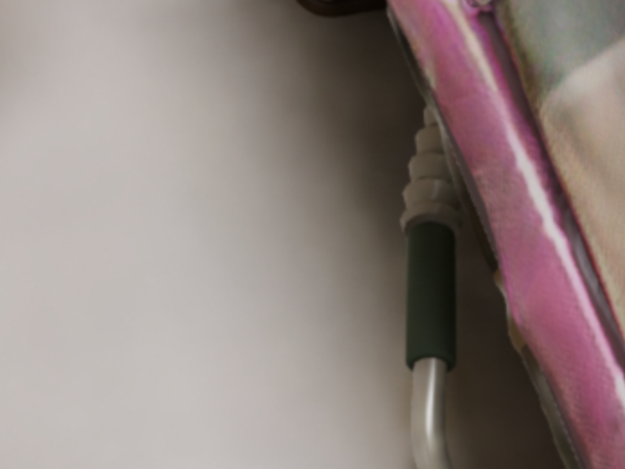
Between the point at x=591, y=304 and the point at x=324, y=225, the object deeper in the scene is the point at x=324, y=225.
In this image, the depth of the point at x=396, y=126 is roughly 1072 millimeters.
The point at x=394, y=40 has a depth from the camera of 1106 millimeters.
